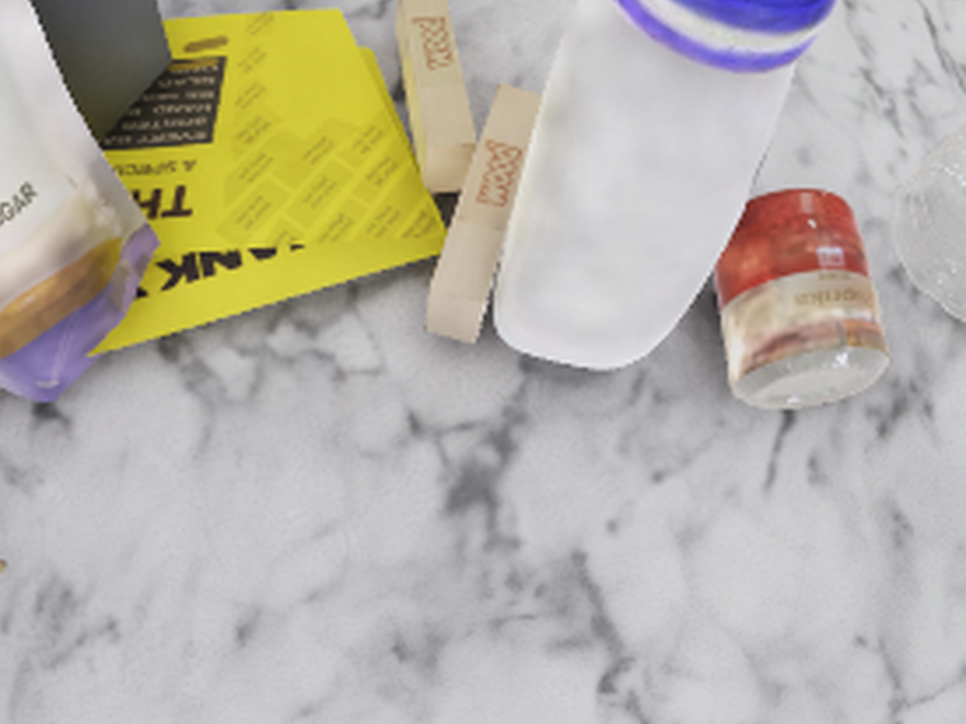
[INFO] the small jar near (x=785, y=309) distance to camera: 21.0 cm
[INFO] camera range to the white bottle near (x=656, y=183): 14.6 cm
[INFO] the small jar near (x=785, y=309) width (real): 4.5 cm
